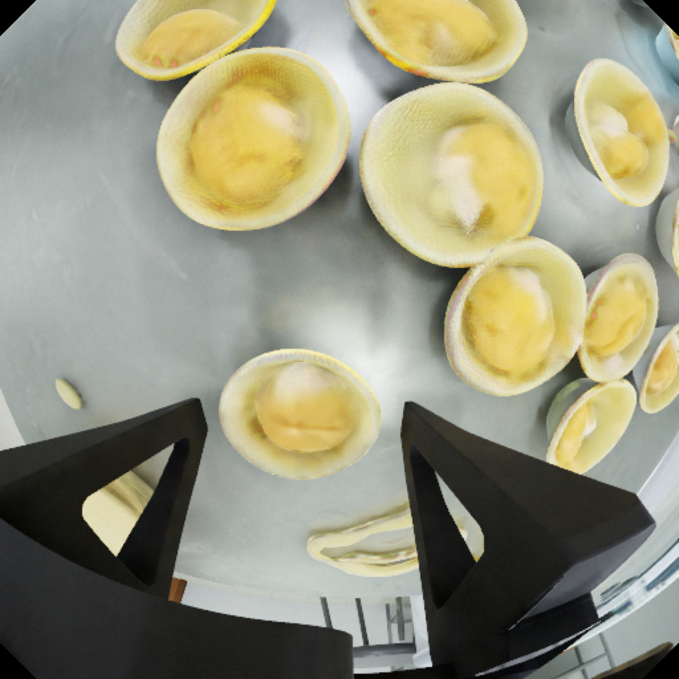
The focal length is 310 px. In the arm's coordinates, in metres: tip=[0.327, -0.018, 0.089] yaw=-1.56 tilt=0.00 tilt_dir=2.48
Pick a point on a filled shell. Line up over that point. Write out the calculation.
Filled shell: pixel (444, 149)
Where the gripper would land: (305, 386)
Offset right in the image ≈ 0.045 m
Offset up in the image ≈ 0.085 m
Image right, in the arm's axes = (cos(yaw), sin(yaw)) = (cos(-1.56), sin(-1.56)) = (0.011, -1.000)
Image up, in the arm's axes = (-sin(yaw), cos(yaw)) = (1.000, 0.011)
Move = offset right * image right + offset up * image up = 0.045 * (0.011, -1.000) + 0.085 * (1.000, 0.011) = (0.085, -0.044) m
Target = tip + move = (0.327, -0.018) + (0.085, -0.044) = (0.412, -0.062) m
Distance to move = sqrt(0.085^2 + (-0.044)^2) = 0.096 m
Lined up to begin with (within 0.02 m)? 0.096 >= 0.02, so no
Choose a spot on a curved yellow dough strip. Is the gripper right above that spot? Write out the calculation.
Curved yellow dough strip: pixel (360, 561)
Where the gripper would land: (305, 386)
Offset right in the image ≈ 0.026 m
Offset up in the image ≈ -0.131 m
Image right, in the arm's axes = (cos(yaw), sin(yaw)) = (cos(-1.56), sin(-1.56)) = (0.011, -1.000)
Image up, in the arm's axes = (-sin(yaw), cos(yaw)) = (1.000, 0.011)
Move = offset right * image right + offset up * image up = 0.026 * (0.011, -1.000) + (-0.131) * (1.000, 0.011) = (-0.131, -0.027) m
Target = tip + move = (0.327, -0.018) + (-0.131, -0.027) = (0.196, -0.045) m
Distance to move = sqrt((-0.131)^2 + (-0.027)^2) = 0.134 m
Lined up (within 0.02 m)? 0.134 >= 0.02, so no
